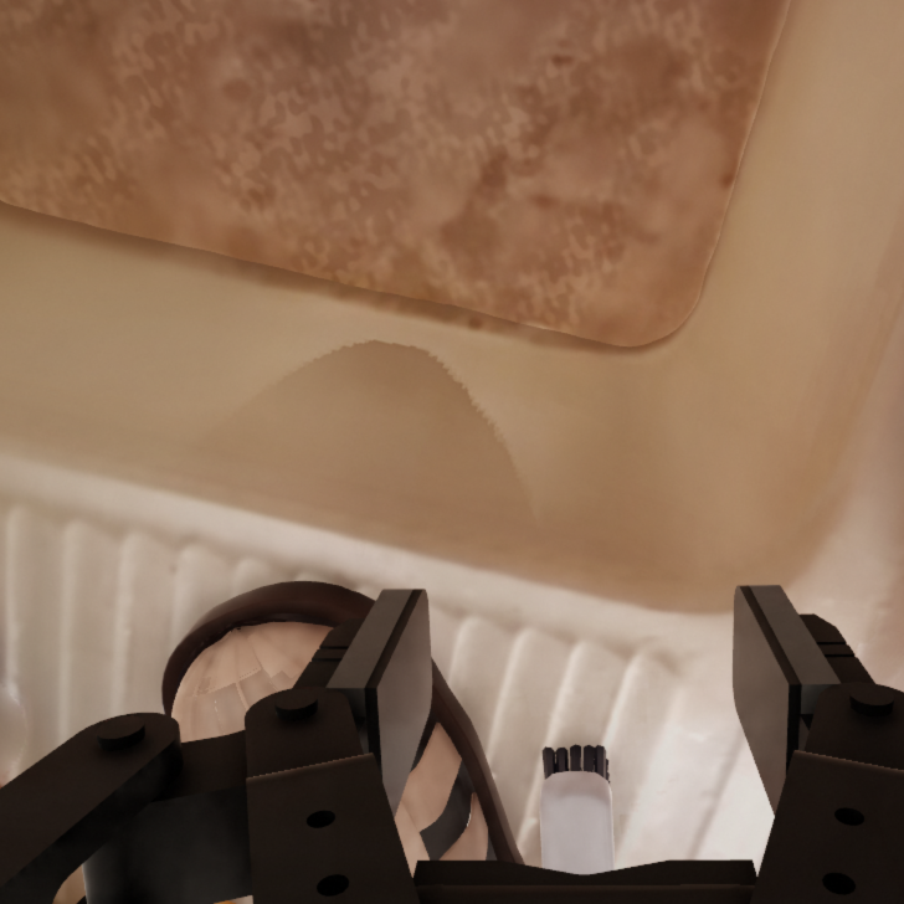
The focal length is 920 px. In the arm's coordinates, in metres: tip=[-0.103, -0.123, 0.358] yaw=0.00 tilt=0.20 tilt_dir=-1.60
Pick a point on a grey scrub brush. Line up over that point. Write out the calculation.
Grey scrub brush: pixel (563, 791)
Going straight down, the gripper lands at: (580, 245)
Offset right in the picture ≈ -0.007 m
Offset up in the picture ≈ -0.145 m
Picture right, in the arm's axes = (cos(yaw), sin(yaw)) = (cos(0.00), sin(0.00)) = (1.000, 0.000)
Picture up, in the arm's axes = (-sin(yaw), cos(yaw)) = (0.000, 1.000)
Move = offset right × picture right + offset up × picture up = -0.007 × (1.000, 0.000) + (-0.145) × (0.000, 1.000) = (-0.007, -0.145) m
New position = tip + move = (-0.103, -0.123) + (-0.007, -0.145) = (-0.110, -0.268) m
Distance to move = √((-0.007)² + (-0.145)²) = 0.145 m
Lined up to begin with (within 0.02 m)? 0.145 ≥ 0.02, so no
